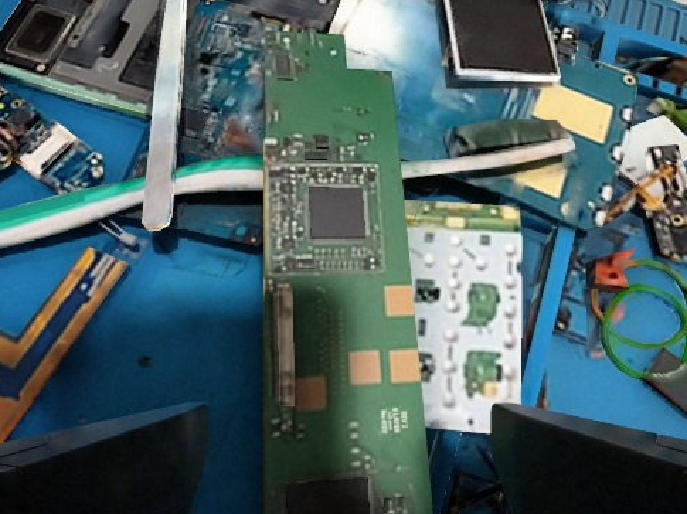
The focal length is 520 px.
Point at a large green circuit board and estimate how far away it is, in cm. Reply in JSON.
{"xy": [340, 292], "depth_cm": 13.7}
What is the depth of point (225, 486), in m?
0.14
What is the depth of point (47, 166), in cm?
16.1
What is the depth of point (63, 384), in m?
0.14
